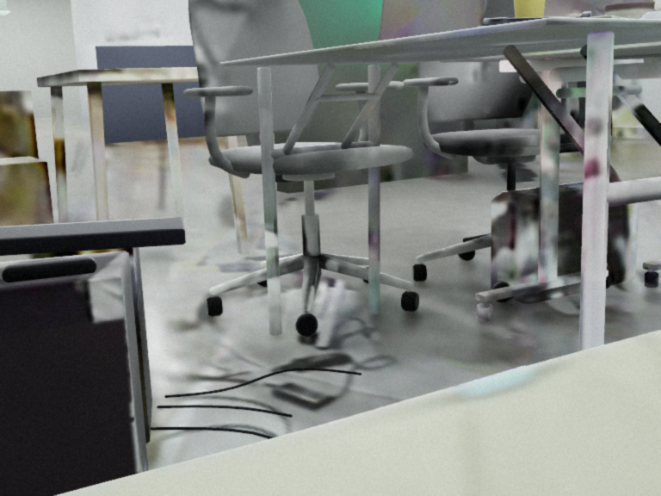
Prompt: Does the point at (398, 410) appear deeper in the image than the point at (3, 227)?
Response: nope

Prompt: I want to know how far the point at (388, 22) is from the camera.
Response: Looks like 1.8 metres.

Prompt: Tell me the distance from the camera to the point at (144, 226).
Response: The camera is 1.4 metres from the point at (144, 226).

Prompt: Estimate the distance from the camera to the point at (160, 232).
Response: Roughly 1.3 metres from the viewpoint.

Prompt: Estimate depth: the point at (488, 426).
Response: 0.4 metres.

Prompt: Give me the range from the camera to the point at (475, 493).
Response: 0.3 metres.

